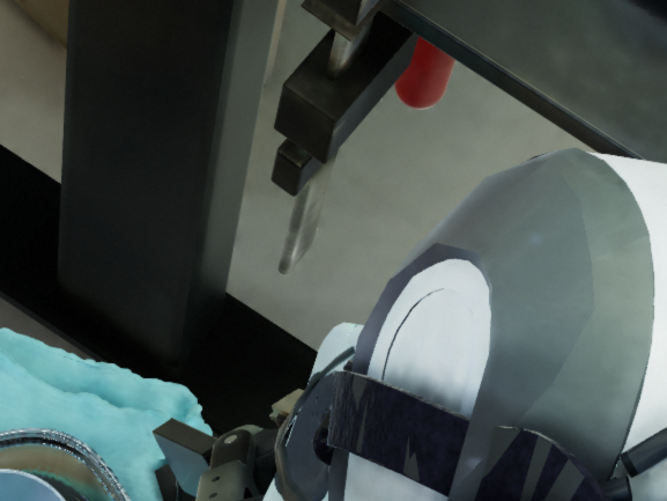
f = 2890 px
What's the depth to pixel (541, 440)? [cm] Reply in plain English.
Pixel (541, 440) is at a depth of 51 cm.
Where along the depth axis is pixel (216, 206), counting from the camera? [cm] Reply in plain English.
From the viewpoint of this photo, pixel (216, 206) is 140 cm away.
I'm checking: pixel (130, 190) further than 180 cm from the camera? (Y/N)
N
